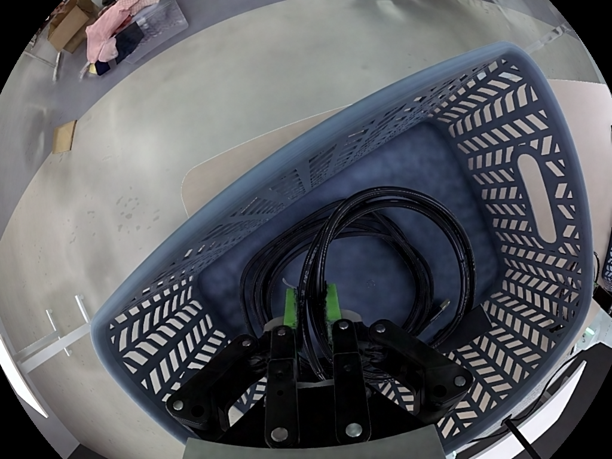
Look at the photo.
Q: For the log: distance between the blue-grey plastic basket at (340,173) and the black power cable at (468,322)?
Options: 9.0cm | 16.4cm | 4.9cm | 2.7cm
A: 16.4cm
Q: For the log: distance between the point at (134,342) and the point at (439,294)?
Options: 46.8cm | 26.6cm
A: 26.6cm
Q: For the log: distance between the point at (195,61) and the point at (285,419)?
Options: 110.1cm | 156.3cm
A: 156.3cm
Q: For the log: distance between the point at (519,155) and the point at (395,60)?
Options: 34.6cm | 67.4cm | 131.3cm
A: 131.3cm
